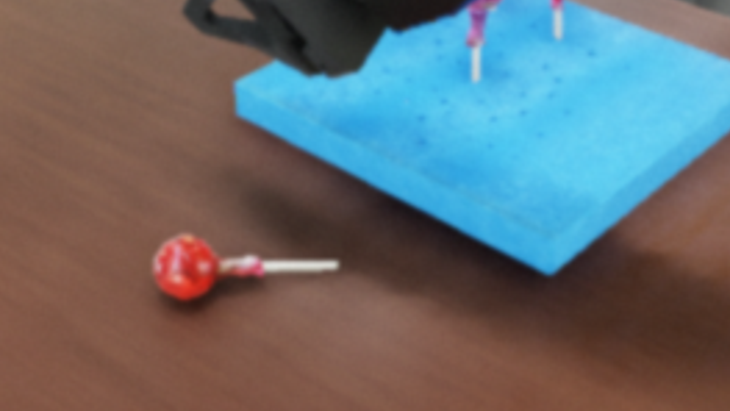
deeper object, the surface at (56,87) vs the surface at (334,317) ... the surface at (56,87)
the surface at (328,376) distance from the red lollipop at pixel (184,273) ... 7 centimetres
camera range to the surface at (23,29) ... 78 centimetres
closer to camera (the surface at (328,376) vs the surface at (381,184)) ... the surface at (328,376)
the red lollipop at pixel (184,273) depth value ... 57 centimetres
the surface at (56,87) distance from the surface at (334,317) ... 24 centimetres
